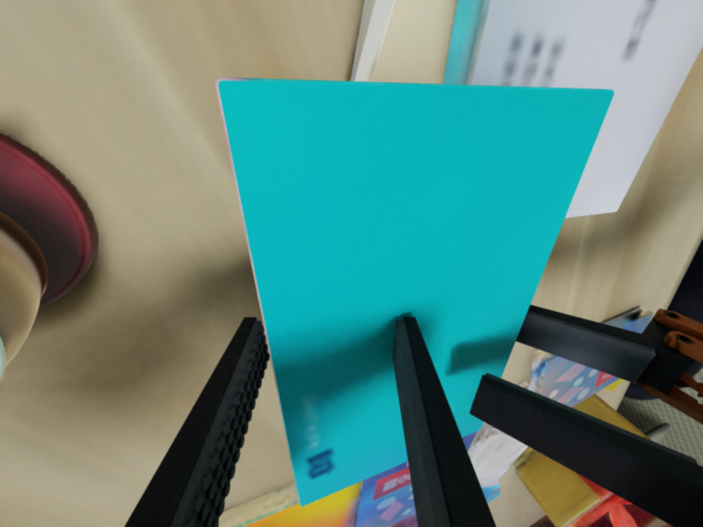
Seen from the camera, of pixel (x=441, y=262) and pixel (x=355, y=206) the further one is pixel (x=441, y=262).
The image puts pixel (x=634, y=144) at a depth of 163 mm.
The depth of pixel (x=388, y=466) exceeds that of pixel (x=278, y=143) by 102 mm.
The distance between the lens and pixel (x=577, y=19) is 115 mm.
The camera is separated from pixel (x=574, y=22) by 115 mm.
